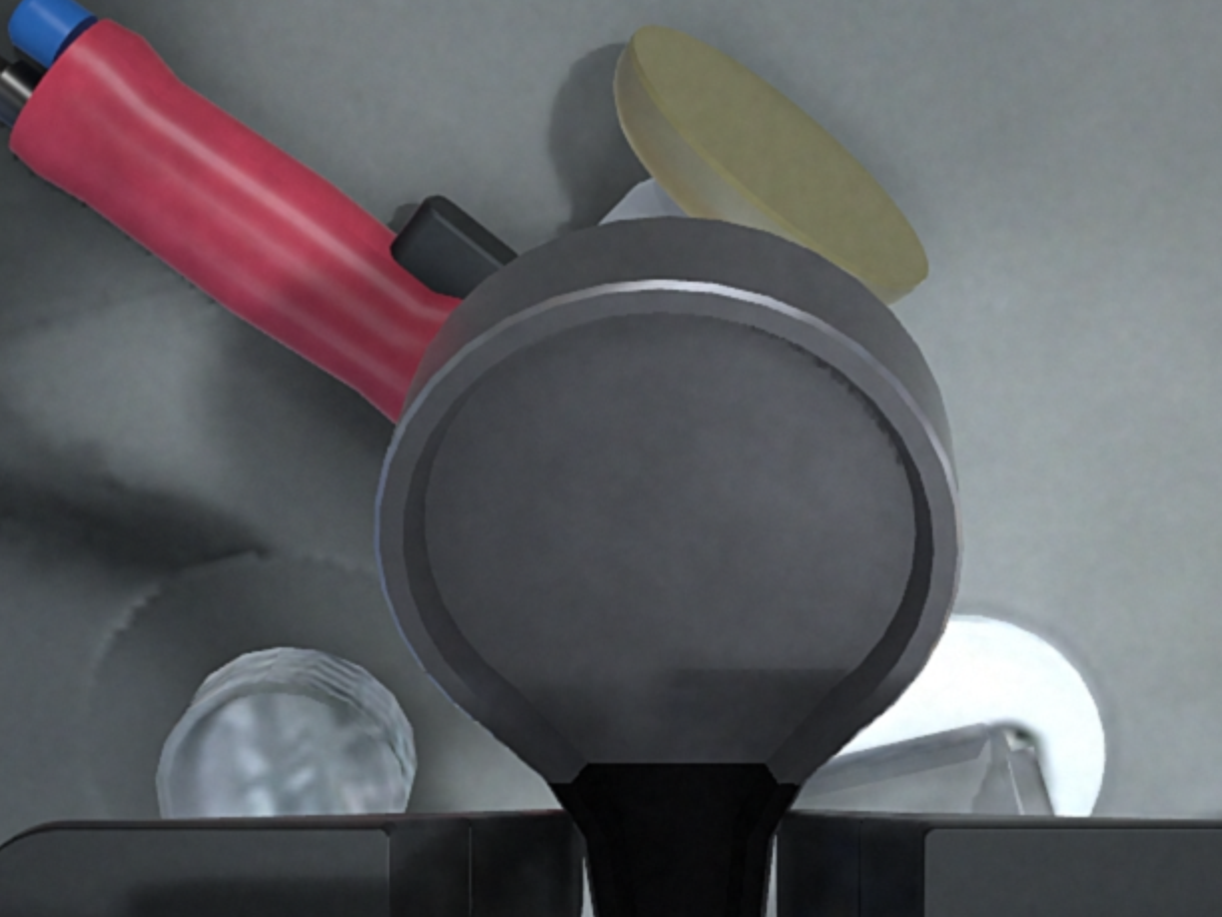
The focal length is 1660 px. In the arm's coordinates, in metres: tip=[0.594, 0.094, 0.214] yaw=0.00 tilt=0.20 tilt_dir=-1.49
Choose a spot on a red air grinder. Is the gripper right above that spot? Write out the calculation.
Red air grinder: at (138, 174)
Going straight down, the gripper lands at: (693, 407)
Gap right in the picture ≈ -0.107 m
Gap up in the picture ≈ 0.045 m
Picture right, in the arm's axes = (cos(yaw), sin(yaw)) = (cos(0.00), sin(0.00)) = (1.000, 0.000)
Picture up, in the arm's axes = (-sin(yaw), cos(yaw)) = (0.000, 1.000)
Move = gap right × picture right + gap up × picture up = -0.107 × (1.000, 0.000) + 0.045 × (0.000, 1.000) = (-0.107, 0.045) m
New position = tip + move = (0.594, 0.094) + (-0.107, 0.045) = (0.487, 0.139) m
Distance to move = √((-0.107)² + 0.045²) = 0.116 m
Lined up (within 0.02 m)? 0.116 ≥ 0.02, so no
